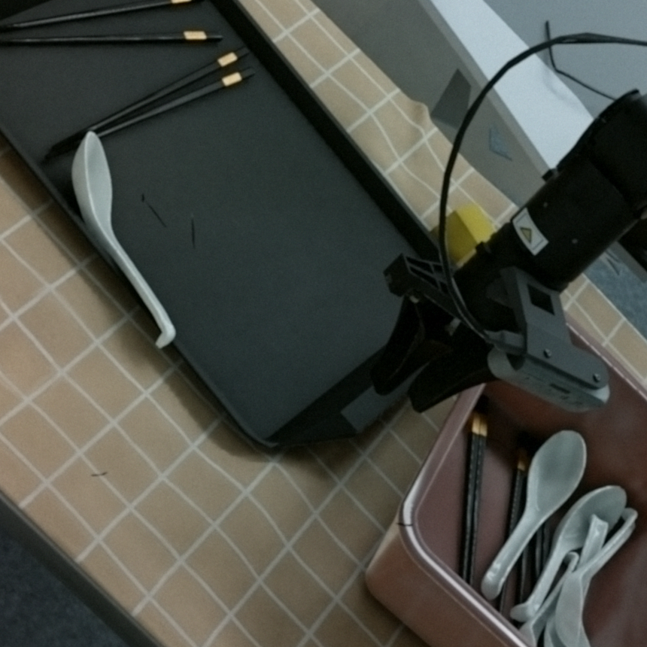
### In three-dimensional space, how far apart are the black chopstick at x=466, y=528 and the black chopsticks at x=470, y=569 in feet?
About 0.1 ft.

### How far does the white spoon at x=549, y=473 lie from the point of view of this shot in feet?
About 4.6 ft.

### Could you estimate how far the black chopsticks at x=470, y=569 is from the camera in feet?
About 4.4 ft.

### What is the depth value of the black chopstick at x=466, y=528 in feet?
About 4.4 ft.

### Compute the depth of pixel x=35, y=5 in camera coordinates. Answer in feet.
About 4.5 ft.

### Who's farther from the camera here, pixel x=146, y=586 or pixel x=186, y=109?
Pixel x=186, y=109.

